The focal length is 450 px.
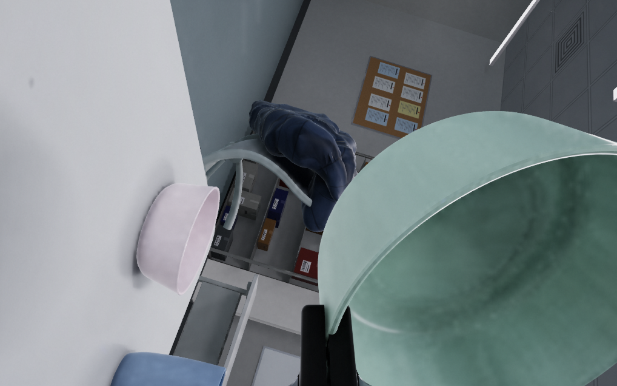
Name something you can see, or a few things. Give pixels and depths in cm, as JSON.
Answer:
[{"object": "pink bowl", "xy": [167, 237], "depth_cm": 41.5}, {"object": "chair", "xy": [286, 151], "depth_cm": 120.5}]

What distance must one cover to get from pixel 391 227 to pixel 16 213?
8.29 inches

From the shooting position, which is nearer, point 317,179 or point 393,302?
point 393,302

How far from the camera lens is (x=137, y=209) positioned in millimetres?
402

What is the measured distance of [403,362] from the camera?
175 millimetres

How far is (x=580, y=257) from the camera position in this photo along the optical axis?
0.555 feet

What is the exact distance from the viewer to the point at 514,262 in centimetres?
18.1

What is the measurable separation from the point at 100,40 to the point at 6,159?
8.9cm

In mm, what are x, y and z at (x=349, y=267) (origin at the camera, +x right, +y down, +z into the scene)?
(10, 19, 114)

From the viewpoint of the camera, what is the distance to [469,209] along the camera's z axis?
161mm

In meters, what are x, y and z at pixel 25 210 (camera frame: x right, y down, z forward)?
(-0.149, 0.009, 0.238)

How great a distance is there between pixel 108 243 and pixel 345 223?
289mm

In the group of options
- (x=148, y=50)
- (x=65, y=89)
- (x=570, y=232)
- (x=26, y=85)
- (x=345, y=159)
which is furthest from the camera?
(x=345, y=159)

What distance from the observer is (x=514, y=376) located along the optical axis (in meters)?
0.172

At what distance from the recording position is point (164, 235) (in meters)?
0.416

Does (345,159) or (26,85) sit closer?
(26,85)

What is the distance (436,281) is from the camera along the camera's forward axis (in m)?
0.178

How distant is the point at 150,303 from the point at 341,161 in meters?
0.754
